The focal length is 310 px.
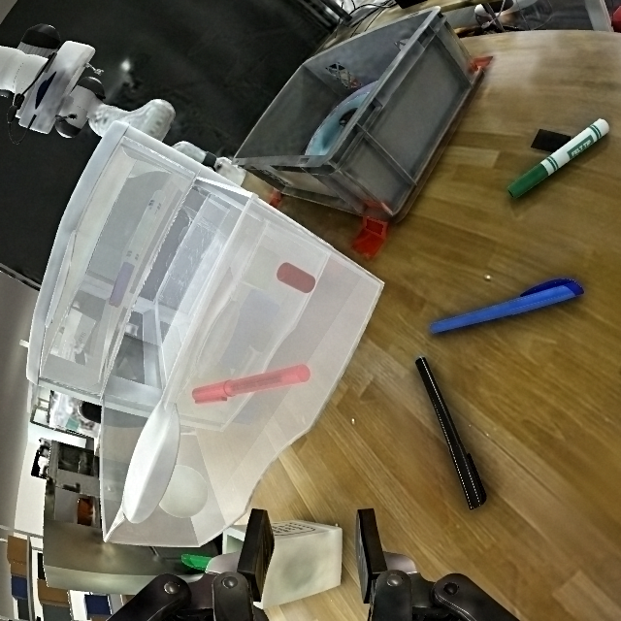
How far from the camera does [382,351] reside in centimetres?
30.2

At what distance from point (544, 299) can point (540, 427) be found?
0.094 meters

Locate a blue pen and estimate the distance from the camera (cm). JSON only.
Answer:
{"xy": [461, 321], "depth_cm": 23.9}

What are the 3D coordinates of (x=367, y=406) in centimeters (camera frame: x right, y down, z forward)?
(5.6, 9.4, 29.2)

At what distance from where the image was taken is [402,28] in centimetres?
29.7

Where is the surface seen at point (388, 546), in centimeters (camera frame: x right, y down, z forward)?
(6.9, 20.9, 21.3)

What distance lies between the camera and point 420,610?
6.1cm

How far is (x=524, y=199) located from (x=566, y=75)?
0.680ft

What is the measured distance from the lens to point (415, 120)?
0.299m

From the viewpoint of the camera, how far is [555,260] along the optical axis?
195 millimetres

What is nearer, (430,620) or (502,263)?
(430,620)

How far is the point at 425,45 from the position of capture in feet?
0.804

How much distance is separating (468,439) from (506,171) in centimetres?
25.8

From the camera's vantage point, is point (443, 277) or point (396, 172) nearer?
point (443, 277)

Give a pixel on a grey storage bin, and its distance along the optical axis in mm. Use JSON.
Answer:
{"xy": [404, 145], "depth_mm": 307}

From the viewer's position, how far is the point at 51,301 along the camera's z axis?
0.190 metres

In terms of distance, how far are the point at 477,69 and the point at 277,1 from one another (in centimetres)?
129.7

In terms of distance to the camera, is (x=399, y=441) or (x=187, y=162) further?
(x=399, y=441)

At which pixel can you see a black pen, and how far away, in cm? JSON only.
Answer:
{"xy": [422, 368], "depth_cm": 25.1}

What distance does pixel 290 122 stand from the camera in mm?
578
